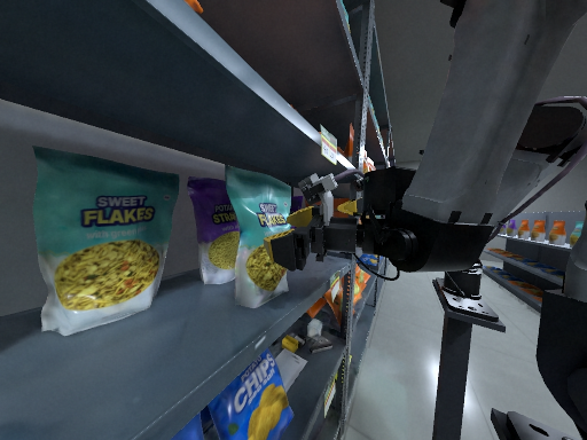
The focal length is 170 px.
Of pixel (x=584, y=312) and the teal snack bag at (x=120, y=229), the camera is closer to pixel (x=584, y=312).
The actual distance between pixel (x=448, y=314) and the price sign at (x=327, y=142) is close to 18.0 inches.
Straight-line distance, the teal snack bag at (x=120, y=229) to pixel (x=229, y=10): 25.2 inches.
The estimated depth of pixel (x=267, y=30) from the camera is 20.7 inches.
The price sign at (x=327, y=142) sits 16.8 inches from the camera.
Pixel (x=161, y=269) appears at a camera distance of 15.1 inches.
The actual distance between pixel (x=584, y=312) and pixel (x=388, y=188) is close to 6.7 inches.
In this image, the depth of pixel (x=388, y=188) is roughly 9.1 inches.
